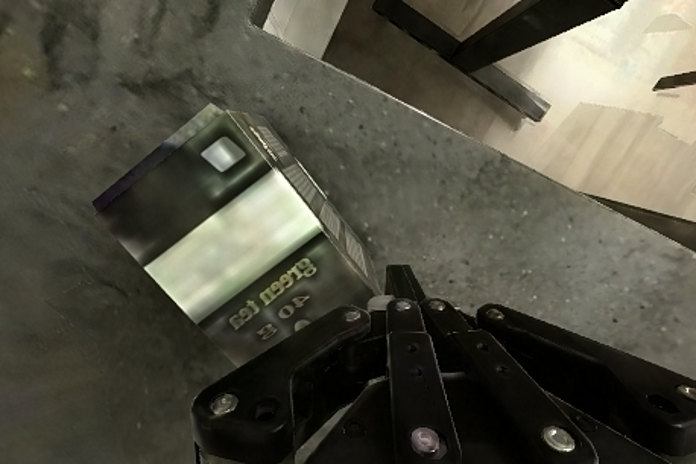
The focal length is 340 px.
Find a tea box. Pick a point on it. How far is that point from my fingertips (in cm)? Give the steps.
Where the fingertips would meet: at (397, 283), depth ≈ 16.7 cm
Tea box: at (239, 177), depth ≈ 16.9 cm
Ahead = object depth − fingertip depth = 16.9 − 16.7 = 0.2 cm
Right of the fingertips ≈ -7.7 cm
Down from the fingertips ≈ -5.1 cm
Distance = √(ahead² + right² + down²) = √(0.2² + (-7.7)² + (-5.1)²) = 9.2 cm
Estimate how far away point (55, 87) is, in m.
0.237
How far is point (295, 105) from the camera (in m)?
0.246
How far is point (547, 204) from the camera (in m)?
0.268
